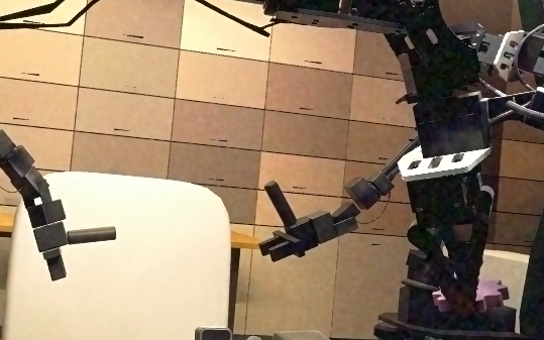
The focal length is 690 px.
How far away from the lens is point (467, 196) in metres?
0.495

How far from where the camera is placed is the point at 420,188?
483 mm

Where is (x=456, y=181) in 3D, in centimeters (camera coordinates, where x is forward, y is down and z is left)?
(47.5, 0.7, -11.9)

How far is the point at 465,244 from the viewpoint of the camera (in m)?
0.597

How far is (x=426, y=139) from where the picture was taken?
53.4 centimetres

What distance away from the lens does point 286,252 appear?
3.845ft

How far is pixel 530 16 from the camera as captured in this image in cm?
139.8

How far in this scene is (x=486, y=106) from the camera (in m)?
0.519

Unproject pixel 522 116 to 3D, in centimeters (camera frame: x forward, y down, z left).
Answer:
(51.0, -3.8, -17.3)

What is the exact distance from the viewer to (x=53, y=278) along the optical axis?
1094mm

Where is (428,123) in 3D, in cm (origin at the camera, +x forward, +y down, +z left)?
(53.1, -3.5, -11.4)

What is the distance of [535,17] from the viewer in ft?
4.556
